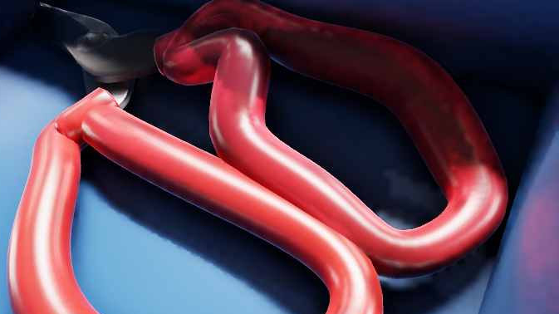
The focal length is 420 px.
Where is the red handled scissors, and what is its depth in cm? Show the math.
Position in the image: (455, 133)
Endpoints: (20, 200), (485, 241)
Size in pixels = √((485 - 20)² + (241 - 200)²) = 467 px
Actual size ≈ 10.3 cm
Depth = focal length × actual size / size in pixels = 420 × 10.3 / 467 = 9.3 cm
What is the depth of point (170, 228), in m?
0.111
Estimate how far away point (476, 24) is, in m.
0.105
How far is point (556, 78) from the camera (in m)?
0.102
